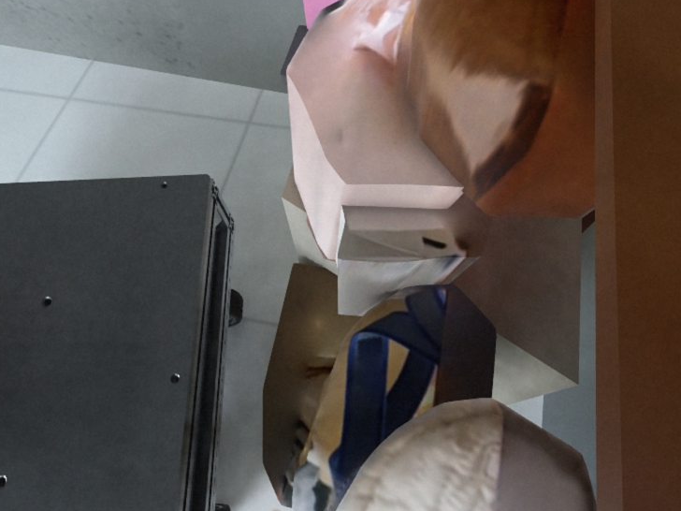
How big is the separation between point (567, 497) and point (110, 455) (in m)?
0.43

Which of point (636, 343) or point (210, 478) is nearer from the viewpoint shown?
point (636, 343)

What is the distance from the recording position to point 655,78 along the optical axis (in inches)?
4.71

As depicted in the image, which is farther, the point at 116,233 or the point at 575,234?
the point at 116,233

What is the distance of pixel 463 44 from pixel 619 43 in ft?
0.24

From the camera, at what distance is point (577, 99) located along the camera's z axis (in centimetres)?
16.8

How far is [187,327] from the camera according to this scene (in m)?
0.48

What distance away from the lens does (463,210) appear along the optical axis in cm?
29.1

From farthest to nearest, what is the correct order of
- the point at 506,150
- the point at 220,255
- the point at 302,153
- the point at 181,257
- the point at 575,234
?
1. the point at 220,255
2. the point at 181,257
3. the point at 575,234
4. the point at 302,153
5. the point at 506,150

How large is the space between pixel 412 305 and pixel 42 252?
1.535ft

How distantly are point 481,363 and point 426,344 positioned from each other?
0.04m

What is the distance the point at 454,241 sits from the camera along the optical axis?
10.97 inches

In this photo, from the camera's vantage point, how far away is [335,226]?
34.5cm

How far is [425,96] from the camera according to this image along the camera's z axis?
22.9cm

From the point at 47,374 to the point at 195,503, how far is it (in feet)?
0.73

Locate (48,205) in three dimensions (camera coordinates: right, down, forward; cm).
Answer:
(-38.0, -6.5, 54.9)

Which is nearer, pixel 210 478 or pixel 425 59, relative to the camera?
pixel 425 59

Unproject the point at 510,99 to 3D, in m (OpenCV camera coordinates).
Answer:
(0.072, -0.066, 0.182)

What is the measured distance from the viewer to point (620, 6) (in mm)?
132

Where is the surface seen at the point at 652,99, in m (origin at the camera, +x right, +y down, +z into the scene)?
(0.085, -0.042, 0.116)

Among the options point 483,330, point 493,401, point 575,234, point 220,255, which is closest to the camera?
point 493,401

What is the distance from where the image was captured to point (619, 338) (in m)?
0.09

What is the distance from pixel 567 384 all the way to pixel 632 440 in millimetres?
382
